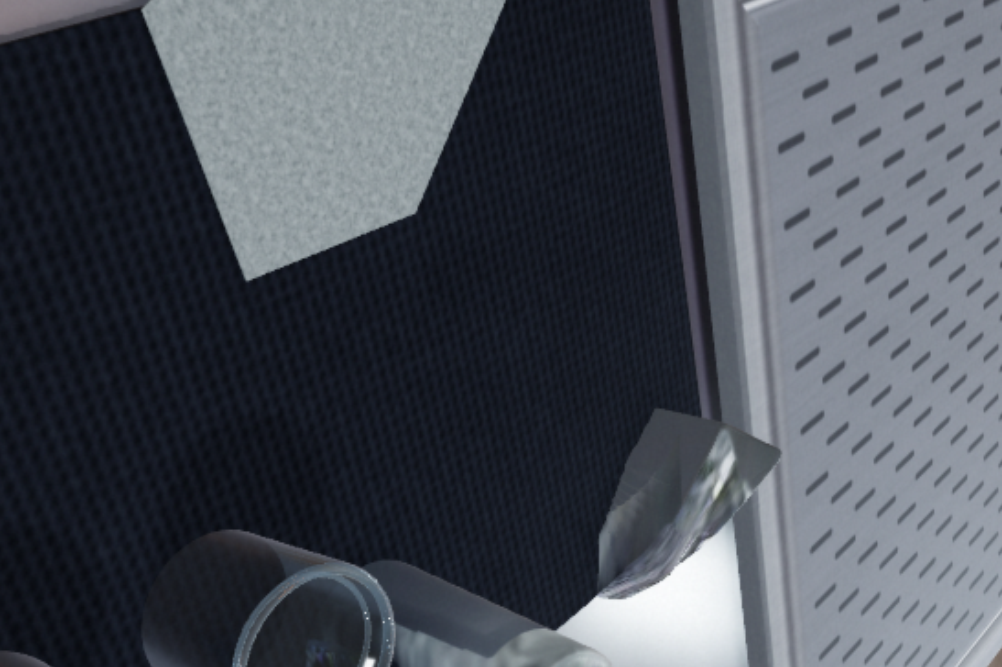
A gripper closing on the shiny grey block needs an opening of about 0.074 meters.
The estimated depth of the clear glass at (315, 666) from the camera is 0.541 meters.
The estimate for the length of the shiny grey block is 0.123 meters.
